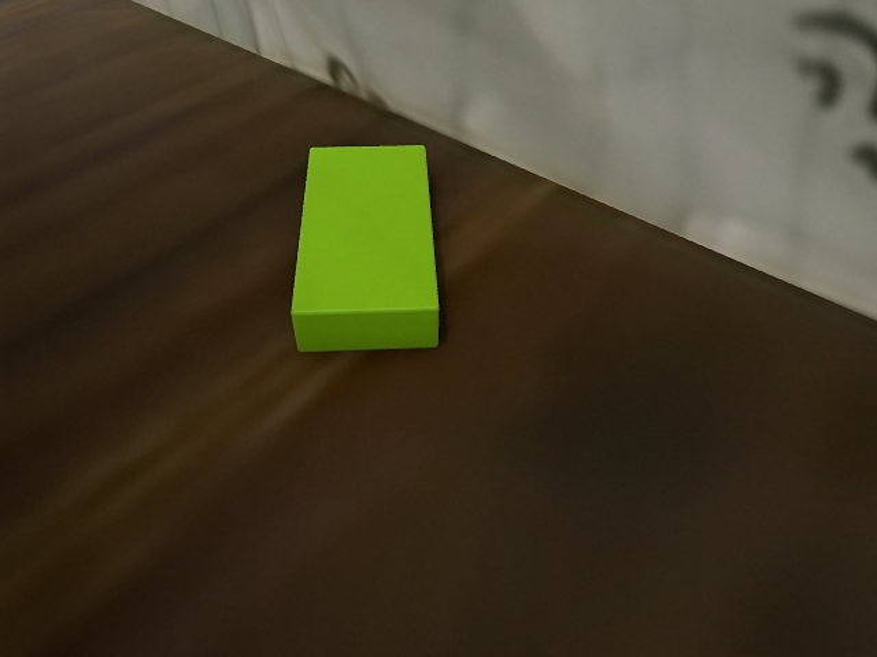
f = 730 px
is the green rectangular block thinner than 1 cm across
no
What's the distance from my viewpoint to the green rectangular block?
around 14.8 cm
